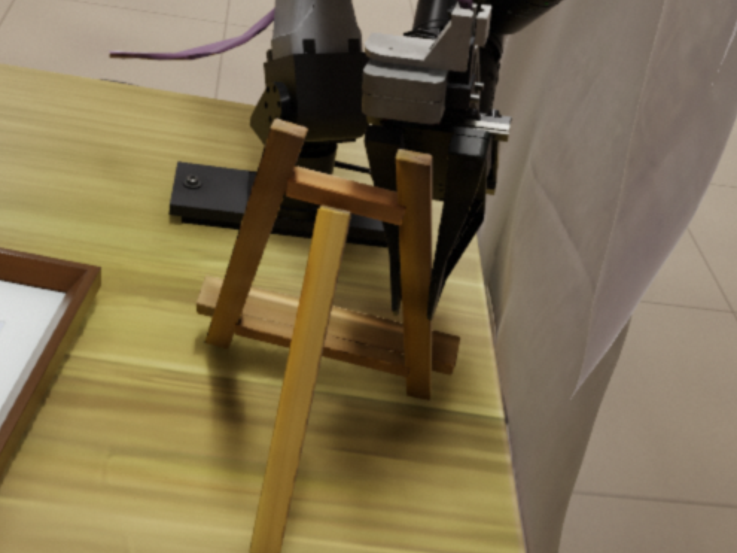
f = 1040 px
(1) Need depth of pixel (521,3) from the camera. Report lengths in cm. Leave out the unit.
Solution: 58
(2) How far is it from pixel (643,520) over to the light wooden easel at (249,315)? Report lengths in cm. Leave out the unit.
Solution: 122
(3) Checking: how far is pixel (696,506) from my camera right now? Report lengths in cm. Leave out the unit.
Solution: 180
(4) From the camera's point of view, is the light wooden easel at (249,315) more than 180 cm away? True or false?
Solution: false
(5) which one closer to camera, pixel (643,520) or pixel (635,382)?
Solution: pixel (643,520)
